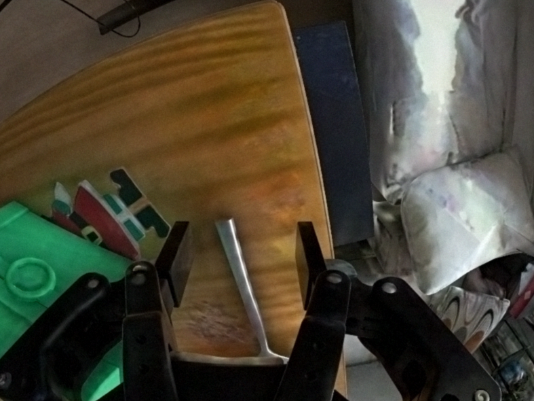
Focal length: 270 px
### Okay so which is closer to the fingers, the surface at (183, 35) or the surface at (244, 190)? Use a full sentence.
Of the surface at (244, 190) and the surface at (183, 35), the fingertips are closer to the surface at (244, 190).

### What distance is the surface at (275, 196) from the robot's fingertips in millimetres? Use a full sentence.
The gap between the jaw tips and the surface at (275, 196) is about 25 mm.

